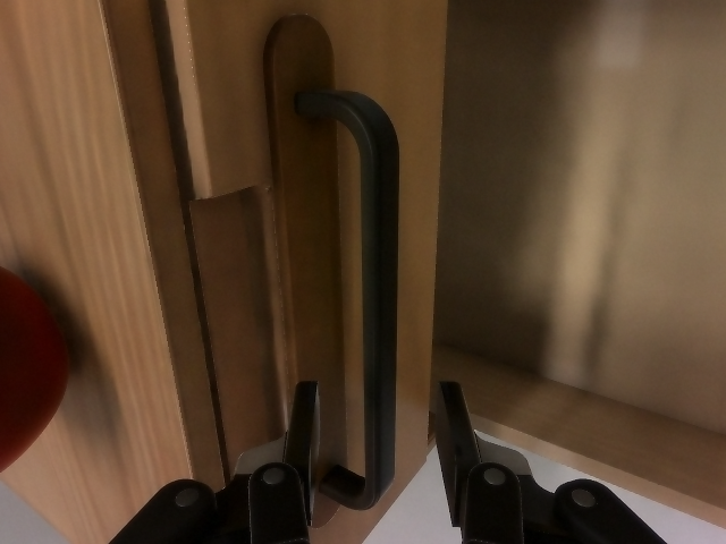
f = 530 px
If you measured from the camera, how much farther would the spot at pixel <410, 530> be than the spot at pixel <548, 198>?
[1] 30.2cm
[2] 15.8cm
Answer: 1
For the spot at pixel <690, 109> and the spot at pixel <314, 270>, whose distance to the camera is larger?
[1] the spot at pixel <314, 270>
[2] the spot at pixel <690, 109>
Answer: 2
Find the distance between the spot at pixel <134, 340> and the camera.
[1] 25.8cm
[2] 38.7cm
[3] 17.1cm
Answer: 3
